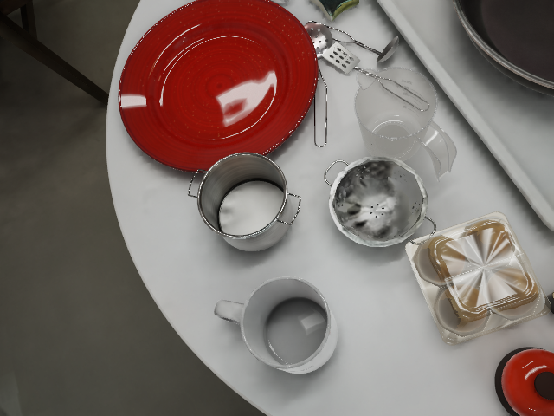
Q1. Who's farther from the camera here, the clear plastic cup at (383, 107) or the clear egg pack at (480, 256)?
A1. The clear plastic cup.

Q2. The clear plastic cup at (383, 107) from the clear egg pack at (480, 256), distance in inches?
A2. Roughly 8.4in.

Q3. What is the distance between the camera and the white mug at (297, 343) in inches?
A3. Roughly 21.1in.

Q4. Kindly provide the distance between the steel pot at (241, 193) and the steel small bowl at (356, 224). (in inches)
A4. Roughly 5.5in.

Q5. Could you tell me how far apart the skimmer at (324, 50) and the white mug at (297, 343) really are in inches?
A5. Roughly 14.3in.

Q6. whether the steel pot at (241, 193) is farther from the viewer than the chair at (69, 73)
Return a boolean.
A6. False

